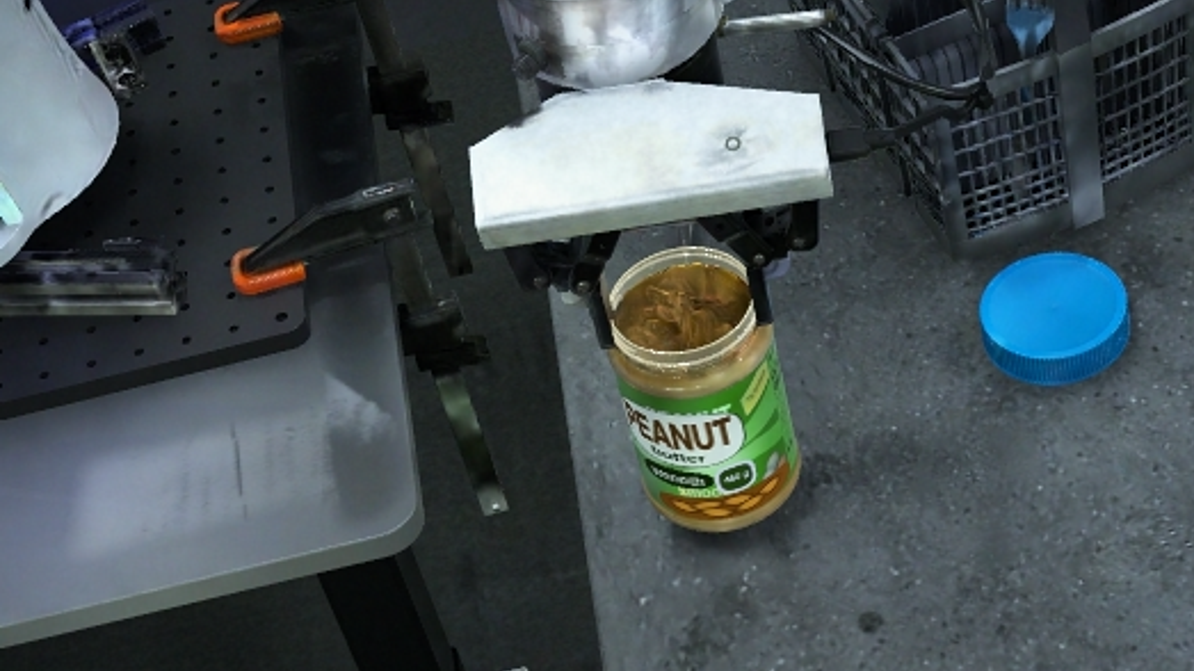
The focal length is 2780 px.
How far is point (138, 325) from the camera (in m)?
1.462
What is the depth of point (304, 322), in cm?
144.5
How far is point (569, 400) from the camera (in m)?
1.395
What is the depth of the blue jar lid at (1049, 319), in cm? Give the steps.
Actual size ≈ 7.2 cm
Edges: (979, 319), (1130, 319)
Size in pixels = 1130 - 979 = 151 px
Depth = focal length · actual size / size in pixels = 2780 · 7.2 / 151 = 132.6 cm
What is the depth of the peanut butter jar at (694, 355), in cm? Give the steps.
Actual size ≈ 13.4 cm
Edges: (666, 251), (741, 528)
Size in pixels = √((741 - 666)² + (528 - 251)²) = 287 px
Depth = focal length · actual size / size in pixels = 2780 · 13.4 / 287 = 129.8 cm
